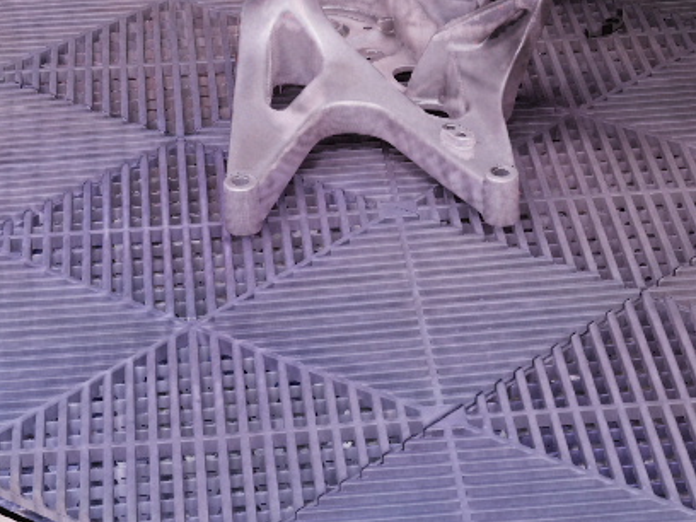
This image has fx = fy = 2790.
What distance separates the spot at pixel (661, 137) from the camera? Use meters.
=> 1.94
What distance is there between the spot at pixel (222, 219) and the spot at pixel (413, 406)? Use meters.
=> 0.29
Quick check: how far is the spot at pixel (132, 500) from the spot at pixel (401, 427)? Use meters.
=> 0.16
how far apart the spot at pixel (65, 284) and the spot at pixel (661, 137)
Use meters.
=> 0.44
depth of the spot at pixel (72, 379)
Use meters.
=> 1.66
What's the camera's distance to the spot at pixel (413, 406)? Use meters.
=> 1.61
